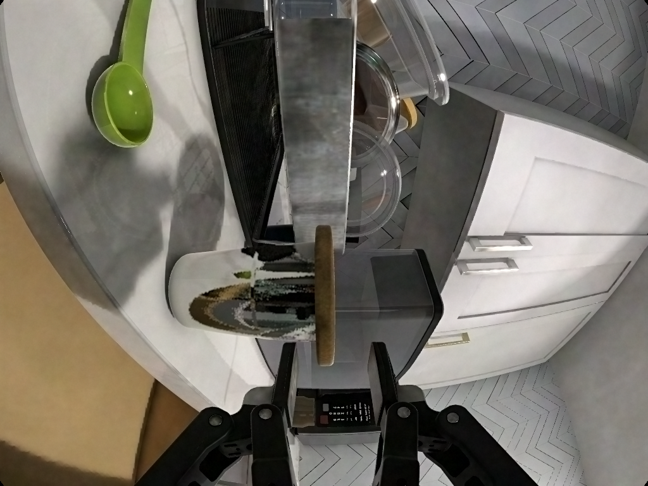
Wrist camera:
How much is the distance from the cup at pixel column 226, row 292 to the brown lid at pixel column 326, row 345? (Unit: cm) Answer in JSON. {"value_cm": 6.5}
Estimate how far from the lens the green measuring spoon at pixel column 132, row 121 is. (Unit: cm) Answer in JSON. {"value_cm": 10.7}
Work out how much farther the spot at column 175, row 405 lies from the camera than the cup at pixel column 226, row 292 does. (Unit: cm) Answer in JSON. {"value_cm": 22.4}
